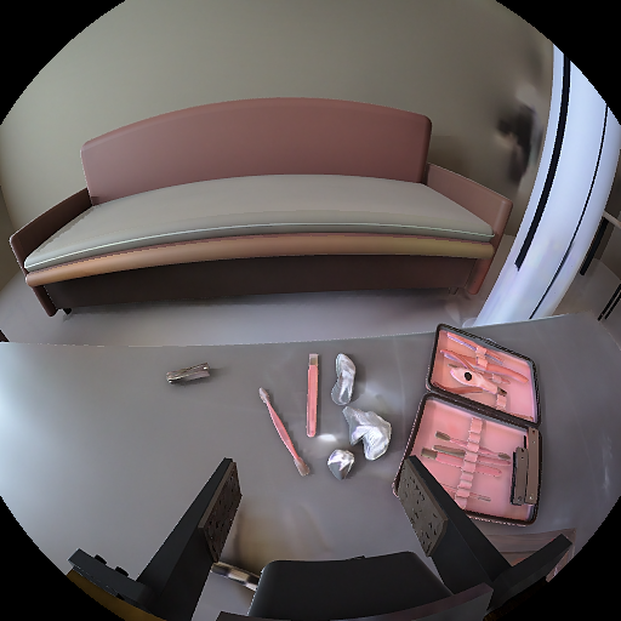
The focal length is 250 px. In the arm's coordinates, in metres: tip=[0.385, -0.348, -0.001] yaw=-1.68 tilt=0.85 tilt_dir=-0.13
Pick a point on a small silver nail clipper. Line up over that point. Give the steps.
Small silver nail clipper: pixel (180, 377)
Where the gripper would land: (314, 497)
Gap right in the image ≈ -0.126 m
Gap up in the image ≈ 0.094 m
Image right, in the arm's axes = (cos(yaw), sin(yaw)) = (cos(-1.68), sin(-1.68)) = (-0.109, -0.994)
Image up, in the arm's axes = (-sin(yaw), cos(yaw)) = (0.994, -0.109)
Move = gap right × image right + gap up × image up = -0.126 × (-0.109, -0.994) + 0.094 × (0.994, -0.109) = (0.107, 0.115) m
Goal = tip + move = (0.385, -0.348) + (0.107, 0.115) = (0.492, -0.233) m
Distance to move = √(0.107² + 0.115²) = 0.157 m
Lined up to begin with (within 0.02 m)? 0.157 ≥ 0.02, so no
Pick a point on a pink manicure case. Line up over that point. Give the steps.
Pink manicure case: pixel (486, 409)
Where the gripper would land: (314, 497)
Gap right in the image ≈ 0.166 m
Gap up in the image ≈ 0.056 m
Image right, in the arm's axes = (cos(yaw), sin(yaw)) = (cos(-1.68), sin(-1.68)) = (-0.109, -0.994)
Image up, in the arm's axes = (-sin(yaw), cos(yaw)) = (0.994, -0.109)
Move = gap right × image right + gap up × image up = 0.166 × (-0.109, -0.994) + 0.056 × (0.994, -0.109) = (0.038, -0.171) m
Goal = tip + move = (0.385, -0.348) + (0.038, -0.171) = (0.423, -0.519) m
Distance to move = √(0.038² + (-0.171)²) = 0.175 m
Lined up to begin with (within 0.02 m)? 0.175 ≥ 0.02, so no
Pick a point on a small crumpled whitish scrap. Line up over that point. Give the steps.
Small crumpled whitish scrap: pixel (342, 460)
Where the gripper would land: (314, 497)
Gap right in the image ≈ 0.021 m
Gap up in the image ≈ 0.028 m
Image right, in the arm's axes = (cos(yaw), sin(yaw)) = (cos(-1.68), sin(-1.68)) = (-0.109, -0.994)
Image up, in the arm's axes = (-sin(yaw), cos(yaw)) = (0.994, -0.109)
Move = gap right × image right + gap up × image up = 0.021 × (-0.109, -0.994) + 0.028 × (0.994, -0.109) = (0.026, -0.024) m
Goal = tip + move = (0.385, -0.348) + (0.026, -0.024) = (0.411, -0.372) m
Distance to move = √(0.026² + (-0.024)²) = 0.035 m
Lined up to begin with (within 0.02 m)? 0.035 ≥ 0.02, so no
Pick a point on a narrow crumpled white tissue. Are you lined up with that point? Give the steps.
Narrow crumpled white tissue: pixel (348, 370)
Where the gripper would land: (314, 497)
Gap right in the image ≈ 0.033 m
Gap up in the image ≈ 0.113 m
Image right, in the arm's axes = (cos(yaw), sin(yaw)) = (cos(-1.68), sin(-1.68)) = (-0.109, -0.994)
Image up, in the arm's axes = (-sin(yaw), cos(yaw)) = (0.994, -0.109)
Move = gap right × image right + gap up × image up = 0.033 × (-0.109, -0.994) + 0.113 × (0.994, -0.109) = (0.109, -0.045) m
Goal = tip + move = (0.385, -0.348) + (0.109, -0.045) = (0.494, -0.393) m
Distance to move = √(0.109² + (-0.045)²) = 0.118 m
Lined up (within 0.02 m)? 0.118 ≥ 0.02, so no
